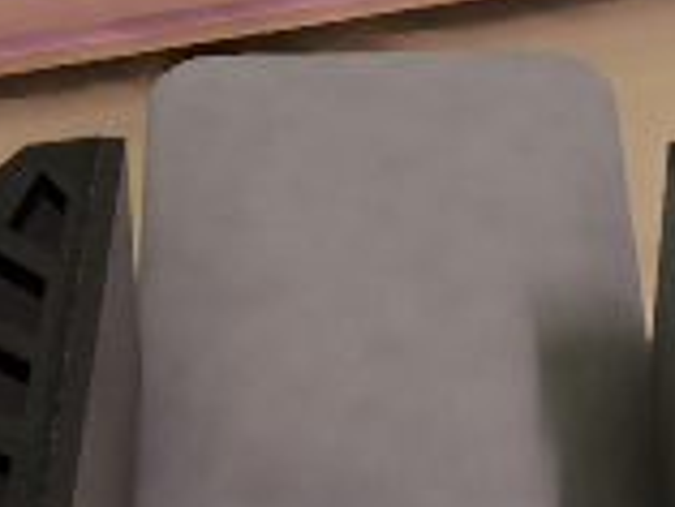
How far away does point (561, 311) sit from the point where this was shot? about 12 cm
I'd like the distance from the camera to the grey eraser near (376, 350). about 12 cm
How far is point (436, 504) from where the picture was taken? about 11 cm
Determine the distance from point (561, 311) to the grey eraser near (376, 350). about 1 cm
